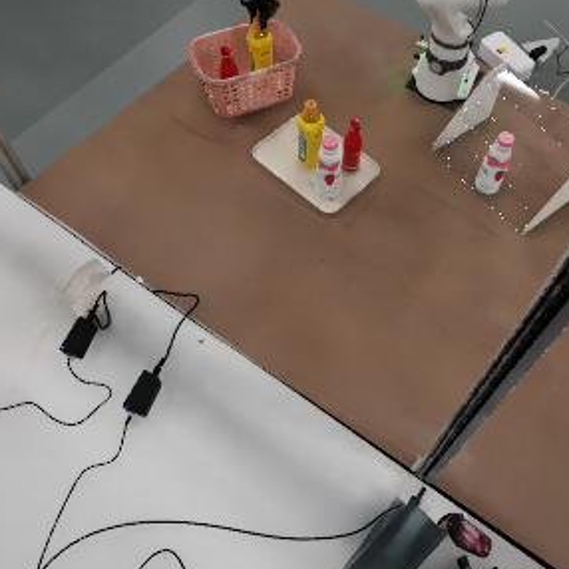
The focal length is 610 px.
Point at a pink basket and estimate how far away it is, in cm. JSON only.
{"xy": [217, 98], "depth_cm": 164.4}
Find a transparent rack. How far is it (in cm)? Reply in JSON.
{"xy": [524, 156], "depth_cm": 160.5}
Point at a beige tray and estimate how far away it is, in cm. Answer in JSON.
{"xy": [277, 150], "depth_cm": 167.5}
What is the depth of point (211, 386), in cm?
131.1
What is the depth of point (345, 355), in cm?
136.9
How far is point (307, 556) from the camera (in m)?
1.149
